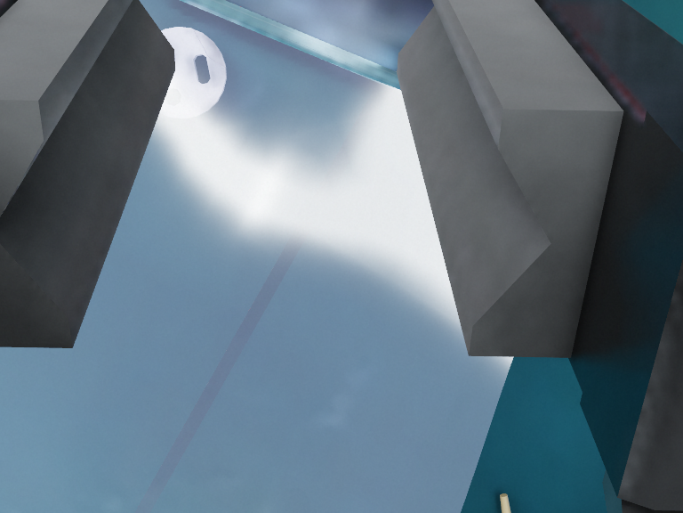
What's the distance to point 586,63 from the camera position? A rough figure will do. 0.06 meters.
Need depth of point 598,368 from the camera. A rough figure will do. 0.06 meters.
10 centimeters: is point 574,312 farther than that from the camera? No.
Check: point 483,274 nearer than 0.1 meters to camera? Yes.
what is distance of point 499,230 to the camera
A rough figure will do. 0.07 meters.
